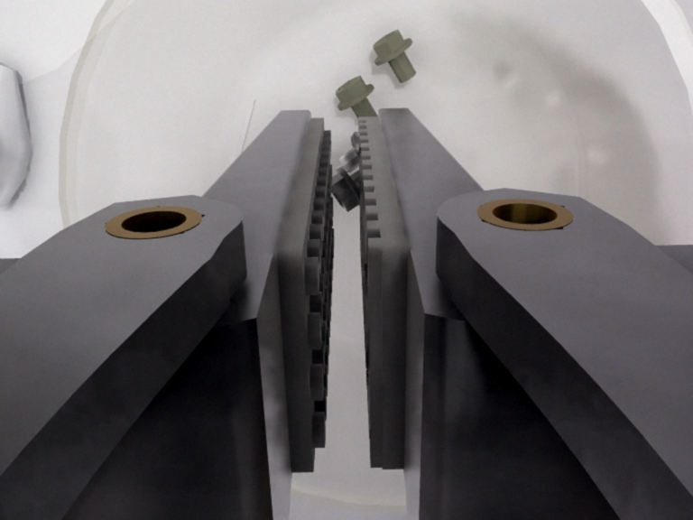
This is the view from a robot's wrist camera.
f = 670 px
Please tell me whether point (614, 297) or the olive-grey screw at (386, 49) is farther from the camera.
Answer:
The olive-grey screw at (386, 49).
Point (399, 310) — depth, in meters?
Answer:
Approx. 0.054 m.
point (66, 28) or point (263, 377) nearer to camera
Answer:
Point (263, 377).
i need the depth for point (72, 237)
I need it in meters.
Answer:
Approx. 0.041 m.
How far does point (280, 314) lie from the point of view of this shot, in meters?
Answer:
Approx. 0.054 m.
